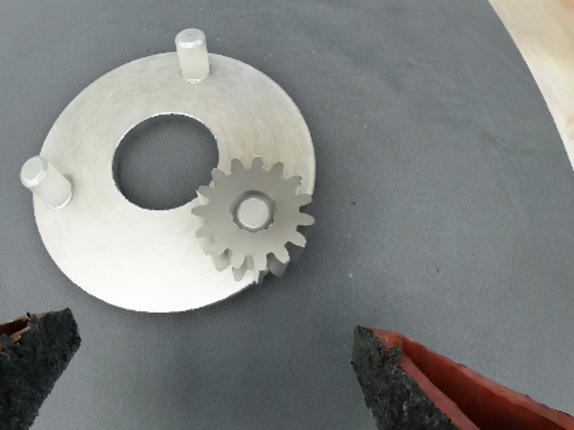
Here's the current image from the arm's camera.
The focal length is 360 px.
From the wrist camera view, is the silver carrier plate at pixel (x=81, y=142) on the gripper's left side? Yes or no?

Yes.

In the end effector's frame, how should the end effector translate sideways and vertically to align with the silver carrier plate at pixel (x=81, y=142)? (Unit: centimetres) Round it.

It's 8 centimetres left and 6 centimetres up in the gripper's frame.

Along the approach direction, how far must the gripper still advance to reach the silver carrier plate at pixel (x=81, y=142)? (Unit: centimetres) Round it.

I'd say 9 centimetres.

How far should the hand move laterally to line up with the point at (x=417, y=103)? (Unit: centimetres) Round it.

It's 10 centimetres right.

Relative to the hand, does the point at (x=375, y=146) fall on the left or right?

I'm going with right.

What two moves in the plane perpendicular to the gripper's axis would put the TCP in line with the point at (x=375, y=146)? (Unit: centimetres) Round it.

The in-plane displacement from the gripper axis to the point at (x=375, y=146) amounts to 7 centimetres right and 6 centimetres up.

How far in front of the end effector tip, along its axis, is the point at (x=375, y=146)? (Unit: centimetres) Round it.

The point at (x=375, y=146) is 10 centimetres ahead.

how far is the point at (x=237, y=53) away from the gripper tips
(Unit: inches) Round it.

Roughly 7 inches.

